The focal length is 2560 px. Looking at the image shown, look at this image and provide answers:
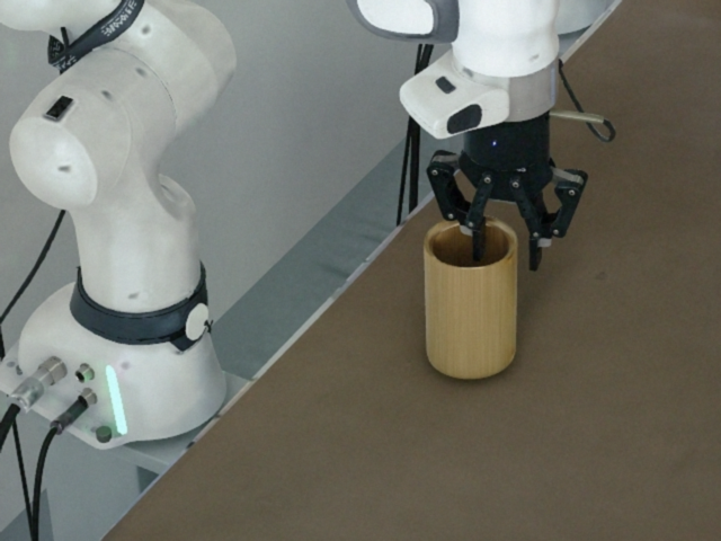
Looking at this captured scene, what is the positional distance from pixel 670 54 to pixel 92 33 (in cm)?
75.0

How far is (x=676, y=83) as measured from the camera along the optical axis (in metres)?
2.683

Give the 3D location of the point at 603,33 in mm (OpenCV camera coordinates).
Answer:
(263, -256, 2767)

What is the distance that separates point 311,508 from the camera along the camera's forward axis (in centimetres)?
218.7

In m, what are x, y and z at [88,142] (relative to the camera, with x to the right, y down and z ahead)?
(-0.230, -0.108, 2.160)

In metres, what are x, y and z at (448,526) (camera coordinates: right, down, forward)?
(0.075, 0.217, 2.164)

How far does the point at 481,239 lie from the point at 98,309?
1.192 feet

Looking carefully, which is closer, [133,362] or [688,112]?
[133,362]

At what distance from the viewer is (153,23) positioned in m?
2.235

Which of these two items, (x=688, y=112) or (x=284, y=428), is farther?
(x=688, y=112)

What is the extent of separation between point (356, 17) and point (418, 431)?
0.385 metres

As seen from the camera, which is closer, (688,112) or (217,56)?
(217,56)

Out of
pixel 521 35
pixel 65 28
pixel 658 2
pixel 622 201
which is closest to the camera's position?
pixel 521 35

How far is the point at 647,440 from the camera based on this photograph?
2.244 m

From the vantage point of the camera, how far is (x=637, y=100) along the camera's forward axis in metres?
2.660

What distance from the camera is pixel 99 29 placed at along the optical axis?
223.1 cm

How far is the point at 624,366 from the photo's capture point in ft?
7.621

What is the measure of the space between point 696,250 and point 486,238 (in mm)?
263

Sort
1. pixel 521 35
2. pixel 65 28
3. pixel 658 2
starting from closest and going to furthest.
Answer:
pixel 521 35 < pixel 65 28 < pixel 658 2

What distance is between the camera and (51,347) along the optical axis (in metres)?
2.414

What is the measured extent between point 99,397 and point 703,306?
1.876ft

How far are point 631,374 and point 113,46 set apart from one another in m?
0.550

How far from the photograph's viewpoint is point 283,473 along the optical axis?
87.52 inches
